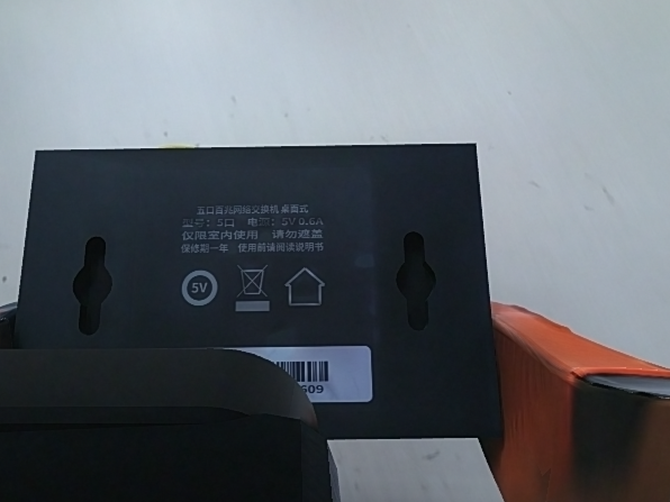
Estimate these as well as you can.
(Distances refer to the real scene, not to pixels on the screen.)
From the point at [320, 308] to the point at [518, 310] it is 0.038 m.
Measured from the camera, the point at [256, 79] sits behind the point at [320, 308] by 0.136 m.
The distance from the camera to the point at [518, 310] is 0.121 m.
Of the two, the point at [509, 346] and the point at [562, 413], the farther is the point at [509, 346].
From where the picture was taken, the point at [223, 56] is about 0.250 m away.
